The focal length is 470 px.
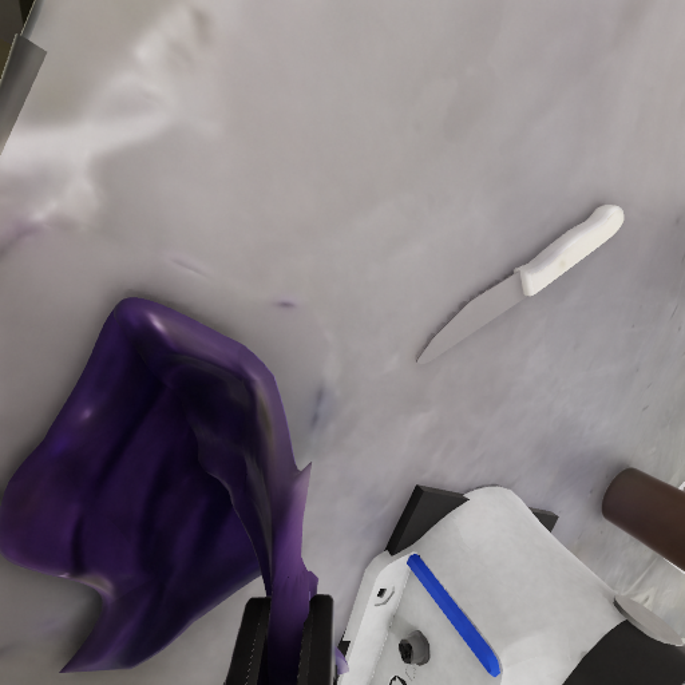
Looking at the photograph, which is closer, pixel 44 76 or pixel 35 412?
pixel 44 76

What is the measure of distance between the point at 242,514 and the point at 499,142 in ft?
0.717

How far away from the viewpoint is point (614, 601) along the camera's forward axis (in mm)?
258

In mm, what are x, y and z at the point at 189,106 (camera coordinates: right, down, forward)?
(-55, -84, 168)

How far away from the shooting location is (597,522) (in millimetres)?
444

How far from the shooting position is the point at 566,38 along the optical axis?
248 mm

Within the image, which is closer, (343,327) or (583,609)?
(343,327)

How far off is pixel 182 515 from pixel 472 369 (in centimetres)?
18.2

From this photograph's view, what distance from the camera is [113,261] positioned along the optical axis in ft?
0.557

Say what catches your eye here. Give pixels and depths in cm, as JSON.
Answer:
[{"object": "purple cloth", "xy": [143, 505], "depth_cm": 19.0}, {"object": "white handled knife", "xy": [493, 307], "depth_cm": 27.3}]

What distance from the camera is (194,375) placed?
0.173m

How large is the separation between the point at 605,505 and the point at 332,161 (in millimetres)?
403

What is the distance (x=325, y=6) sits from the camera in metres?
0.181

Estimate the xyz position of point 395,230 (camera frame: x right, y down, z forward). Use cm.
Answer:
(2.6, -5.4, 22.8)

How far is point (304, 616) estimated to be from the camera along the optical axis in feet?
0.330

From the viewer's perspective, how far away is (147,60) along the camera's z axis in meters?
0.157

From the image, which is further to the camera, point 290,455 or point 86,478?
point 86,478

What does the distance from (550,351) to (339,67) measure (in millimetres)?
229
